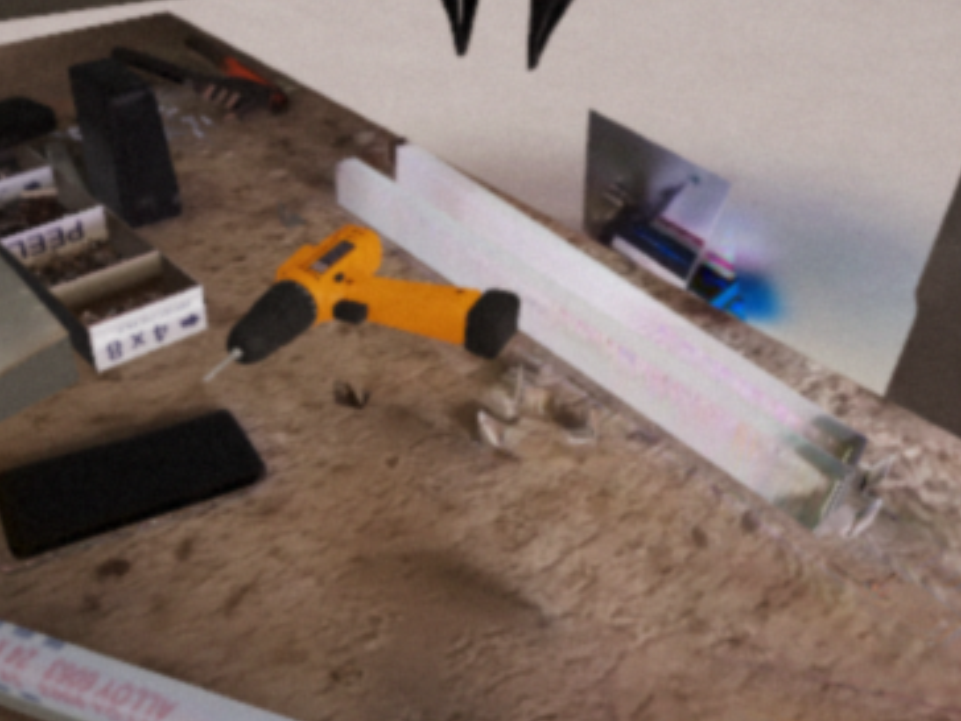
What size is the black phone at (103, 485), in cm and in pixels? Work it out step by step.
Actual span ≈ 16.6 cm
Edge pixels: (0, 519), (248, 439)
Span in the image = √((248 - 0)² + (519 - 439)²) = 261 px
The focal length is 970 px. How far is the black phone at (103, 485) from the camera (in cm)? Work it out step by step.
Distance = focal length · actual span / span in the image = 970 · 16.6 / 261 = 61.7 cm
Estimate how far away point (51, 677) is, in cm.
47.5
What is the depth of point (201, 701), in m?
0.466
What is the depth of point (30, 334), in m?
0.722
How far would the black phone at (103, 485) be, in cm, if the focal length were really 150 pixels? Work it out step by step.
Distance = focal length · actual span / span in the image = 150 · 16.6 / 261 = 9.5 cm
